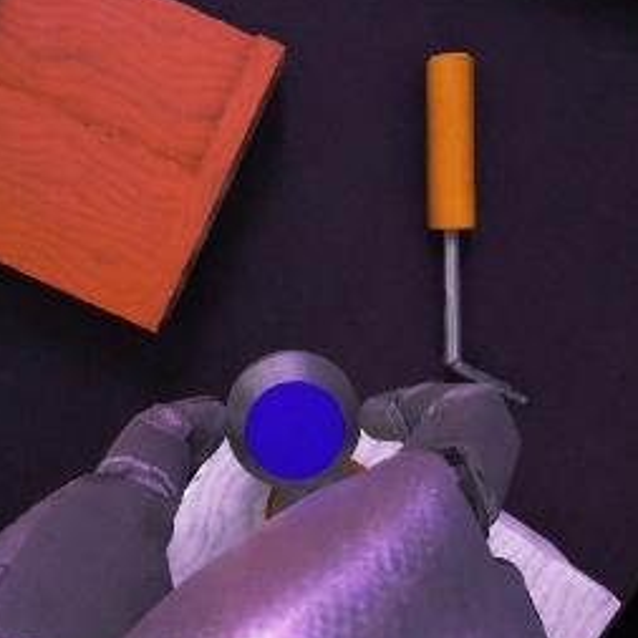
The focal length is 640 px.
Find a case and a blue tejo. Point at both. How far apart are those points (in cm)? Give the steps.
Case: at (152, 104), depth ≈ 26.8 cm
Blue tejo: at (313, 422), depth ≈ 19.8 cm
Difference across the image ≈ 12.8 cm
Depth difference = 26.8 − 19.8 = 7.0 cm
Distance = √(difference across the image² + depth difference²) = √(12.8² + 7.0²) = 14.6 cm
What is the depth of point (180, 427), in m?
0.180
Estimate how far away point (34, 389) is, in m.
0.309
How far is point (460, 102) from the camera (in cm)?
28.4
